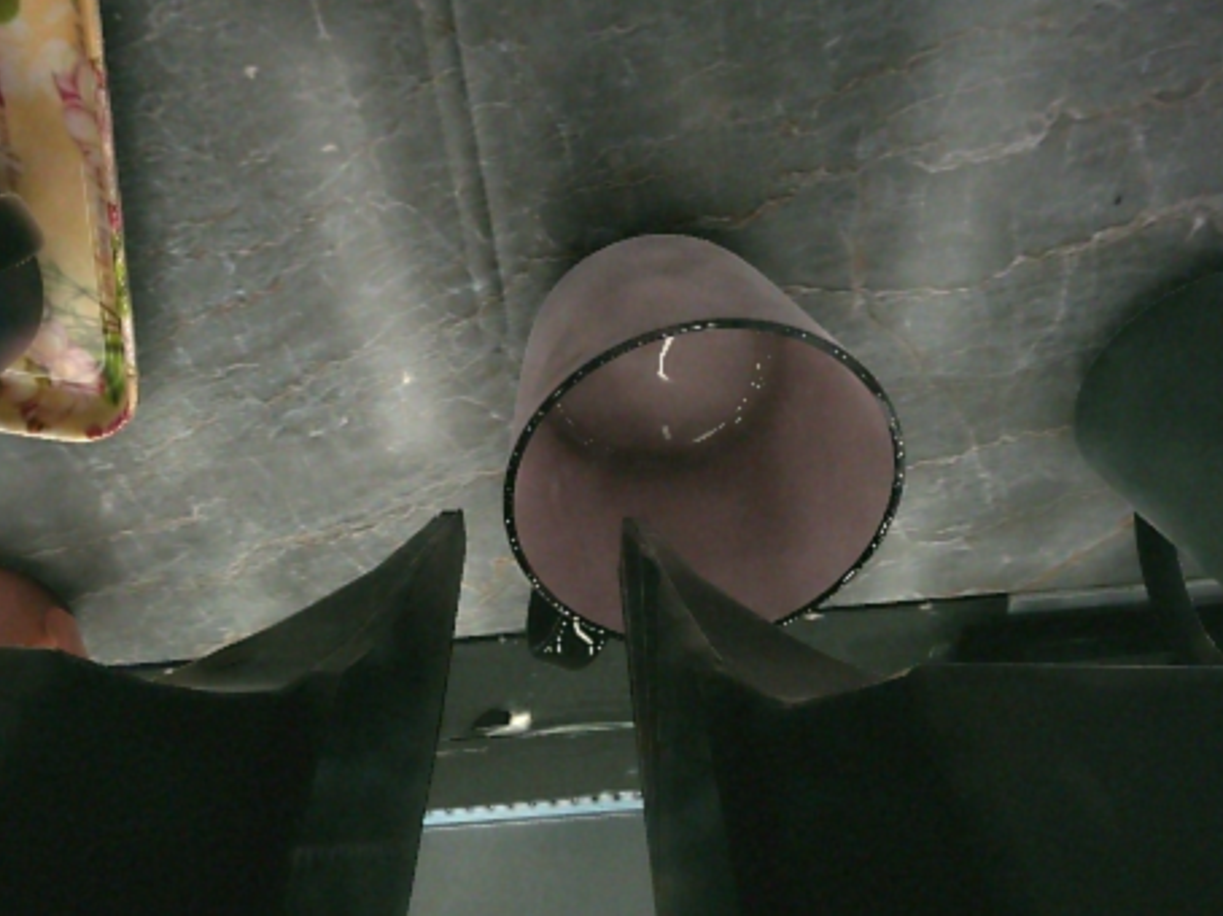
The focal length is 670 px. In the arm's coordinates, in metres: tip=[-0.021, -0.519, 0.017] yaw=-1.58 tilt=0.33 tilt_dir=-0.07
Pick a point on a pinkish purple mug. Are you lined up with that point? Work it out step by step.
Pinkish purple mug: pixel (787, 494)
Spot straight below the gripper: (541, 351)
Offset right in the picture: about 0.071 m
Offset up in the picture: about -0.027 m
Picture right, in the arm's axes = (cos(yaw), sin(yaw)) = (cos(-1.58), sin(-1.58)) = (-0.009, -1.000)
Picture up, in the arm's axes = (-sin(yaw), cos(yaw)) = (1.000, -0.009)
Move = offset right * picture right + offset up * picture up = 0.071 * (-0.009, -1.000) + (-0.027) * (1.000, -0.009) = (-0.028, -0.071) m
New position = tip + move = (-0.021, -0.519) + (-0.028, -0.071) = (-0.049, -0.590) m
Length of the move = sqrt((-0.028)^2 + (-0.071)^2) = 0.076 m
Lined up (within 0.02 m)? 0.076 >= 0.02, so no
